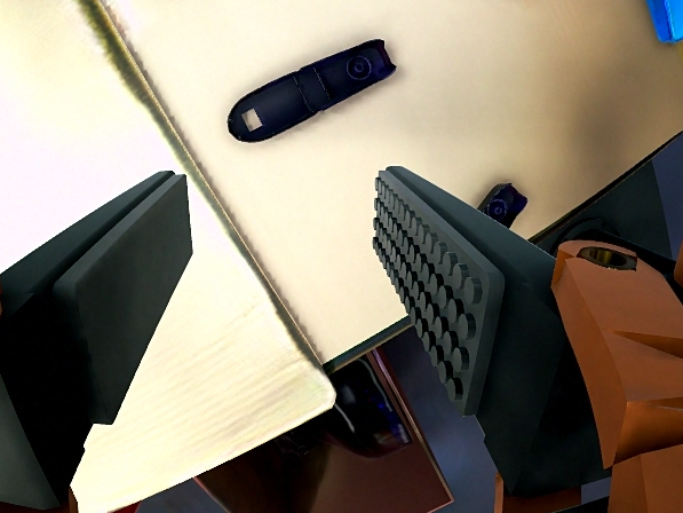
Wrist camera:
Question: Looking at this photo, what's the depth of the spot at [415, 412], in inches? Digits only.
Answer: 49.4

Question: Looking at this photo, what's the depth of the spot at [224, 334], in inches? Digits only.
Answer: 11.1

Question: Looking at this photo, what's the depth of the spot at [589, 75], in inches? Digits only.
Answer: 11.1

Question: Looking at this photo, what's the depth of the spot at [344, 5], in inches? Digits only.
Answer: 9.5

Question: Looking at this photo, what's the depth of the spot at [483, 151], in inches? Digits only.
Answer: 11.2

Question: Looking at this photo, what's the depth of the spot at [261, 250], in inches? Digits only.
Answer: 10.9

